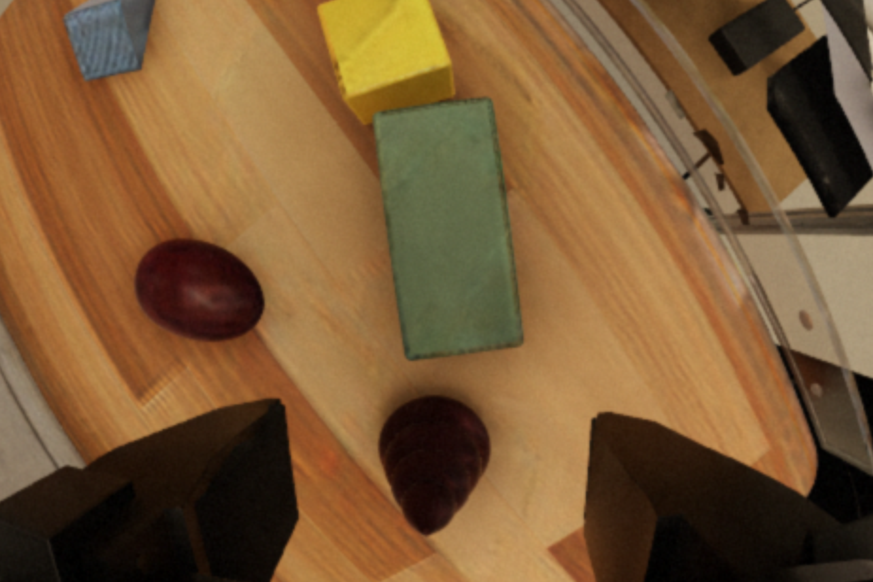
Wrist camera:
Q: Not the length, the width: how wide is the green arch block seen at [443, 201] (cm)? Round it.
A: Just about 3 cm.
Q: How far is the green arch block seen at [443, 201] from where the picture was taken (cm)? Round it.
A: It's about 11 cm away.
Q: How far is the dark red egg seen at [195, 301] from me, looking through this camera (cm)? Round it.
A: 13 cm, roughly.
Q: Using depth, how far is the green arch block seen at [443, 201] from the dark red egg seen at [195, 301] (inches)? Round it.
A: I'd say 3 in.
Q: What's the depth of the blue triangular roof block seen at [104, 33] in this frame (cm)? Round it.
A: Roughly 12 cm from the viewpoint.
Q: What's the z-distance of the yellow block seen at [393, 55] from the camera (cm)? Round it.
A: 11 cm from the camera.
